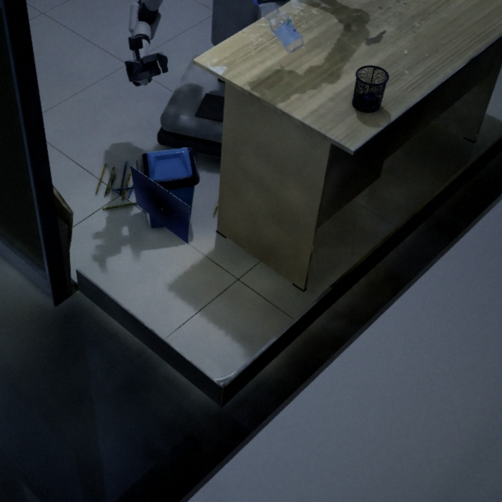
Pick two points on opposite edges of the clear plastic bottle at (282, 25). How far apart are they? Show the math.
Real size: about 15.7 cm
Edges: (268, 3), (297, 49)
Apparent size = sqrt((297 - 268)^2 + (49 - 3)^2) = 54 px
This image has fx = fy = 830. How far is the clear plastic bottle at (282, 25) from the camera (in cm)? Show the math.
Distance from the camera = focal length * real size / apparent size = 830 * 15.7 / 54 = 241.3 cm
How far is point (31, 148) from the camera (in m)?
2.313
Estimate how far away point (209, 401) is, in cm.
256.9
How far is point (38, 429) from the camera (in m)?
2.509
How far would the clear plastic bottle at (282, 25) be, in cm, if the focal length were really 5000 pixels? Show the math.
Distance from the camera = focal length * real size / apparent size = 5000 * 15.7 / 54 = 1453.7 cm
